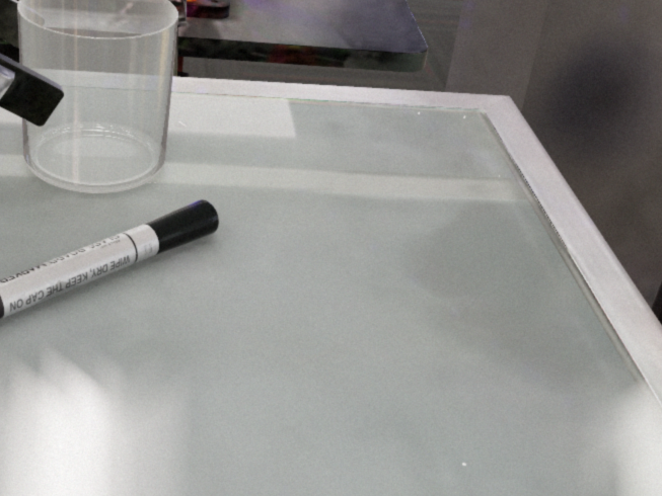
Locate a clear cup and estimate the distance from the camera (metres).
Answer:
(84, 140), 0.543 metres

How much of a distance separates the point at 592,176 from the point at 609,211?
98 millimetres

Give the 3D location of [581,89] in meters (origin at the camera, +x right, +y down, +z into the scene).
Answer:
(0.485, -0.308, 2.133)

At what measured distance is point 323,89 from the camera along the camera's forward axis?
71.8 cm

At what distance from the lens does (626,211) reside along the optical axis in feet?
7.55

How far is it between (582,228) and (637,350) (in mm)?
109

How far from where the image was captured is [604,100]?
2153mm

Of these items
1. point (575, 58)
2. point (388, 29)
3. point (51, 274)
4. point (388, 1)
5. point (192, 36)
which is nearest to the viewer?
point (51, 274)

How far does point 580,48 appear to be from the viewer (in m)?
2.08

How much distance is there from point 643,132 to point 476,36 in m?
0.45

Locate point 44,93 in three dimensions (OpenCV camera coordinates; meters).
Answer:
(-0.135, -0.073, 0.505)

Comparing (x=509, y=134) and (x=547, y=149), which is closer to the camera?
(x=509, y=134)

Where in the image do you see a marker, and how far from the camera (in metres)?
(78, 264), 0.483 metres

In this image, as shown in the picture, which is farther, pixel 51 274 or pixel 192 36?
pixel 192 36

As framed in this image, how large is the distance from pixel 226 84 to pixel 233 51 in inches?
4.52

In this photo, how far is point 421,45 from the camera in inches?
33.32

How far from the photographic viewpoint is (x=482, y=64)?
240.0cm

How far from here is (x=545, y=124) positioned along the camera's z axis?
2165mm

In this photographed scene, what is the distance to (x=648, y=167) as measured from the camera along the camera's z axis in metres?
2.25
